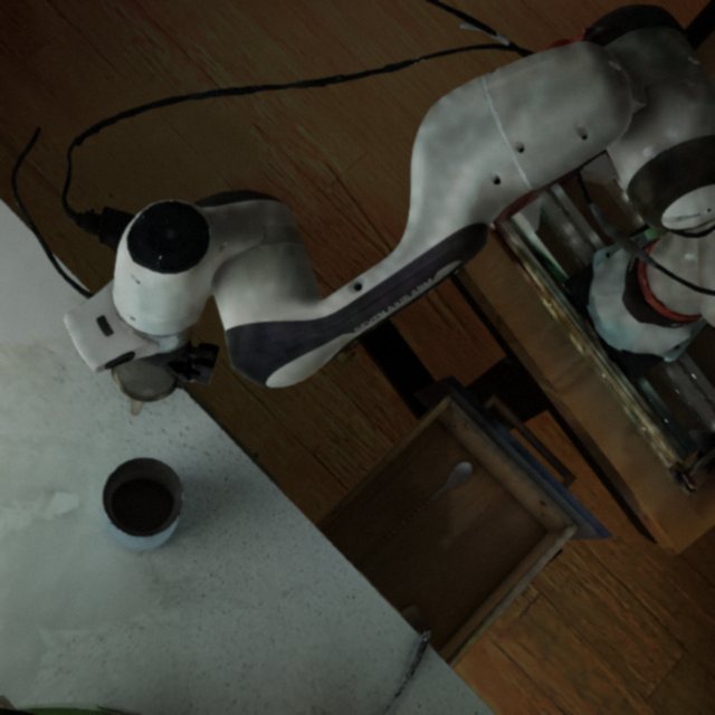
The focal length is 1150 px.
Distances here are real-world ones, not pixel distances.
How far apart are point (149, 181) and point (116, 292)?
134.2 cm

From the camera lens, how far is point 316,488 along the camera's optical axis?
2286mm

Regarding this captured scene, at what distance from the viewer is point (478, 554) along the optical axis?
1.692 metres

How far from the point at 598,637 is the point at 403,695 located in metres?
1.101

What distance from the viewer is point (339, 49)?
2531 millimetres

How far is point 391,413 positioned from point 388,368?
0.464 feet

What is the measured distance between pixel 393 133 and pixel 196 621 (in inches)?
57.63

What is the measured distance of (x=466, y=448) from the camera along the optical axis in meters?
1.728

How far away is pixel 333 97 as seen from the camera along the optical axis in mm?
2500

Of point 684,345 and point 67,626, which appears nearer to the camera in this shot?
point 67,626

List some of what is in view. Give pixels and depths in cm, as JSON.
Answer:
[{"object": "silver cylinder", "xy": [137, 520], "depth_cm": 131.1}, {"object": "open wooden drawer", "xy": [494, 516], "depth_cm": 171.1}, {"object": "bar spoon", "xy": [461, 468], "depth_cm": 171.5}]

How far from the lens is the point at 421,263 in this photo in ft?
3.264

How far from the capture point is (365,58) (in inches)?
99.93

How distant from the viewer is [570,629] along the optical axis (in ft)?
7.590

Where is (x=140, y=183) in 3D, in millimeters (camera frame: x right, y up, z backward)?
(-447, 357, -2370)

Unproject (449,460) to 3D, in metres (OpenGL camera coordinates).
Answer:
(0.137, -0.154, -1.719)

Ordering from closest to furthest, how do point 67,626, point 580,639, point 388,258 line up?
point 388,258, point 67,626, point 580,639

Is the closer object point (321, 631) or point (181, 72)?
point (321, 631)
